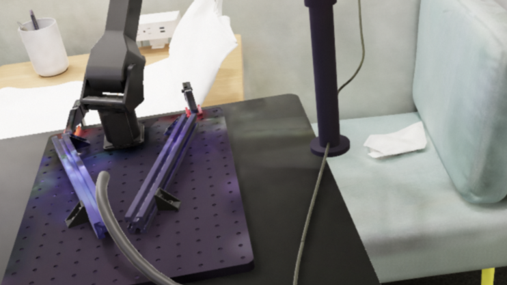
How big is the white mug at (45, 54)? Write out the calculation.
True span ≈ 11.9 cm
Endpoints: (38, 30), (52, 76)
Span in the image = √((52 - 38)² + (76 - 30)²) = 48 px
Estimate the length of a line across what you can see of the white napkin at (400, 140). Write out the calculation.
True span ≈ 15.3 cm
Endpoints: (369, 149), (424, 134)
Span in the image = √((424 - 369)² + (149 - 134)²) = 57 px
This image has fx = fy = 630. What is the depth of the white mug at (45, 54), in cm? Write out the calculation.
Distance from the camera = focal length × true span / span in the image = 630 × 11.9 / 48 = 156.2 cm
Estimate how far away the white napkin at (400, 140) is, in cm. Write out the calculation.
Distance from the camera = focal length × true span / span in the image = 630 × 15.3 / 57 = 169.1 cm
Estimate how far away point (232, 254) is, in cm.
75.7
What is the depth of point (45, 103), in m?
1.442
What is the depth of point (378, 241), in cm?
137.6
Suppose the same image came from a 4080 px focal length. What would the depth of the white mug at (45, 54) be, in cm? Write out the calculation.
Distance from the camera = focal length × true span / span in the image = 4080 × 11.9 / 48 = 1011.5 cm
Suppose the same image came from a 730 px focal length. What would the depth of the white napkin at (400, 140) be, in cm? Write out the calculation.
Distance from the camera = focal length × true span / span in the image = 730 × 15.3 / 57 = 195.9 cm
